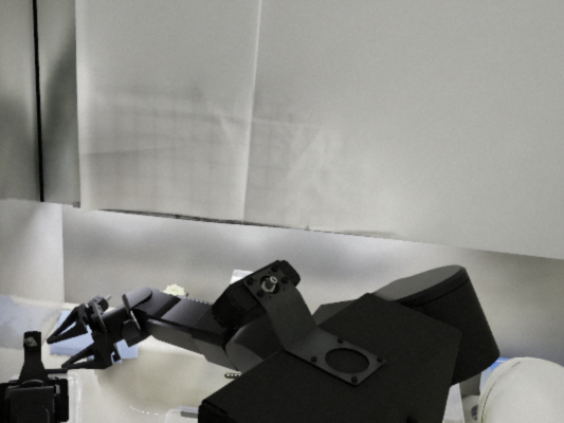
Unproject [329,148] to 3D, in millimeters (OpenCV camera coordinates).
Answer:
(84, -111, 1389)

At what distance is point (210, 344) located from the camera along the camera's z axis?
121.6 centimetres

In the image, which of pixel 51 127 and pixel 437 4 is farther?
pixel 51 127

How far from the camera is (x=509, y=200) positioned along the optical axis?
1406mm

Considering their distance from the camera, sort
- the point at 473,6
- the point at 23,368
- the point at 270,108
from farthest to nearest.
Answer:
the point at 270,108, the point at 473,6, the point at 23,368

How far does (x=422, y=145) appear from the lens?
1.376 metres

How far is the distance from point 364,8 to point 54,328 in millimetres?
896

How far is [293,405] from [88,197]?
0.879 m

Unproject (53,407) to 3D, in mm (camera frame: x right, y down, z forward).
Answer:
(-311, 268, 1068)

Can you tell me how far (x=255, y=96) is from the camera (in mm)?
1360

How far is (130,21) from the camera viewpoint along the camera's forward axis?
4.326ft

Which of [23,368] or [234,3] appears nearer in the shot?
[23,368]

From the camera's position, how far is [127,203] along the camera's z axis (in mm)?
1449

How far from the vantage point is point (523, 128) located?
1.353 meters

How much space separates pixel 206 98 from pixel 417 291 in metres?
0.659

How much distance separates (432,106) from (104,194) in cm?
60.5

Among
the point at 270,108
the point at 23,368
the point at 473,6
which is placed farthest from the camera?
the point at 270,108

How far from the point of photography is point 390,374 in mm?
699

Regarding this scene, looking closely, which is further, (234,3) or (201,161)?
(201,161)

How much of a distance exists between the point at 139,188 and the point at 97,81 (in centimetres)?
20.8

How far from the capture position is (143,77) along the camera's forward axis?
1357mm

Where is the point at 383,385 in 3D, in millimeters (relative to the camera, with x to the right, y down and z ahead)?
(88, 150, 684)

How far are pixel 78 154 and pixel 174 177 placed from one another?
0.178m
